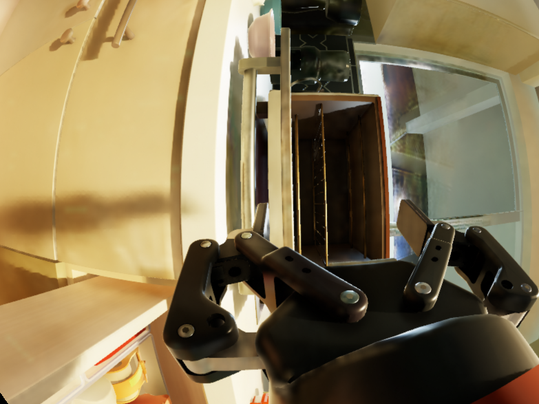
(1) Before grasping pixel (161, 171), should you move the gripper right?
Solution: nope
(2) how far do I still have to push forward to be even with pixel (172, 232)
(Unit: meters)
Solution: 0.049 m
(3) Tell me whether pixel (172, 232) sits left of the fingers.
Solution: yep
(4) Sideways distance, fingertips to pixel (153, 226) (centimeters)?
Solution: 17.4 cm left
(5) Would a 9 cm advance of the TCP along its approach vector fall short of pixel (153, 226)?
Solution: nope
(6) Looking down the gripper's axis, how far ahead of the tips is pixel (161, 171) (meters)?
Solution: 0.077 m
